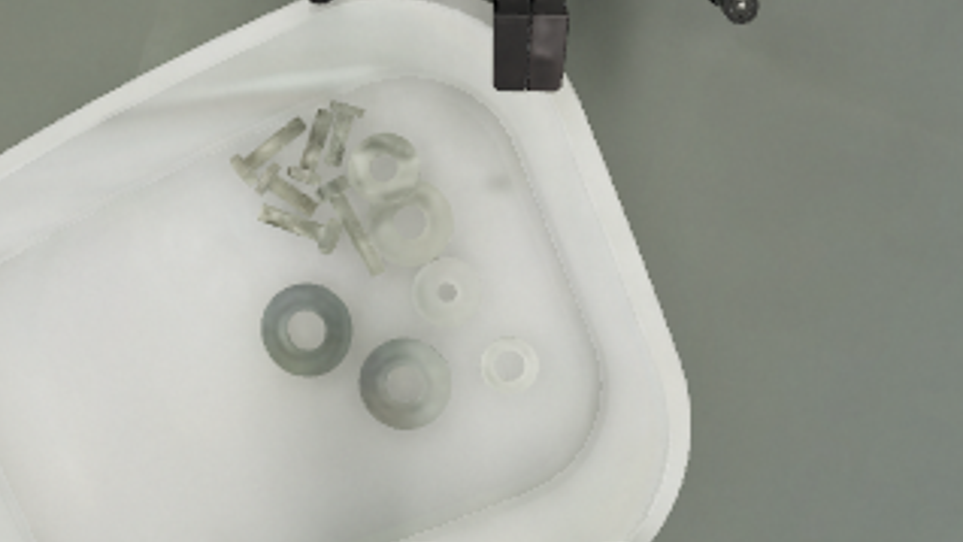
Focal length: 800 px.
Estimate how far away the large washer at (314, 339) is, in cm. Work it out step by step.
Physical size ~ 2.9 cm
Edge pixels: (272, 297), (338, 363)
Size in pixels = sqrt((338 - 272)**2 + (363 - 297)**2) = 93 px
Distance from the camera = focal length * physical size / size in pixels = 800 * 2.9 / 93 = 24.9 cm
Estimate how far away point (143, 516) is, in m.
0.25
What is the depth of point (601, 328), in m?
0.23
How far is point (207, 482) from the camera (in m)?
0.25
